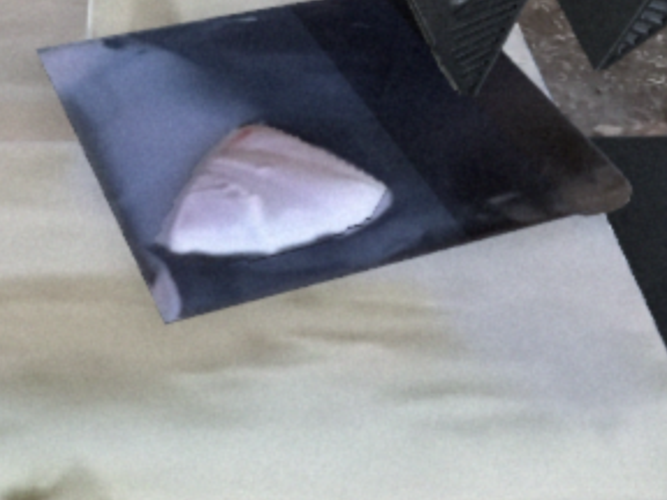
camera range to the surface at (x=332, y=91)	35.5cm.
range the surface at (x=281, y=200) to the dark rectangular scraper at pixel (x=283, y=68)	6.8cm.
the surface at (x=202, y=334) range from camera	28.3cm.
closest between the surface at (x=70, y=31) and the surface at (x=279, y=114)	The surface at (x=279, y=114).
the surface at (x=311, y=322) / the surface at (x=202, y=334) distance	2.6cm.
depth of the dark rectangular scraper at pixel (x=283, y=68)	36.2cm.
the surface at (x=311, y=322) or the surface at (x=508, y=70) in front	The surface at (x=311, y=322).
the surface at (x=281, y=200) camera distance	30.8cm.
